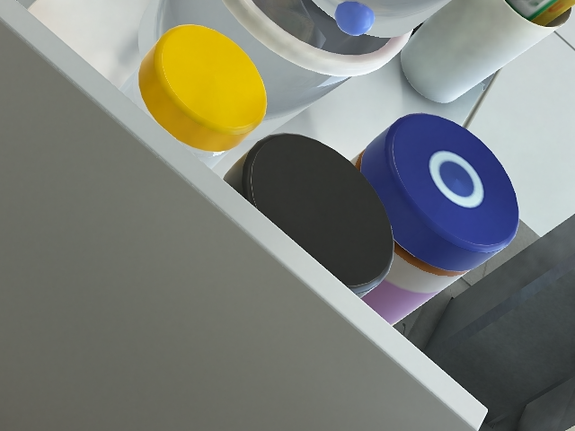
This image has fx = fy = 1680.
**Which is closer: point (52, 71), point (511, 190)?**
point (52, 71)

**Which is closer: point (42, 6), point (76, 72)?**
point (76, 72)

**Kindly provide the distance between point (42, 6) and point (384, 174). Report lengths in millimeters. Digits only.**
283

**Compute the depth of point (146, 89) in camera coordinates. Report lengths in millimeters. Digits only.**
918

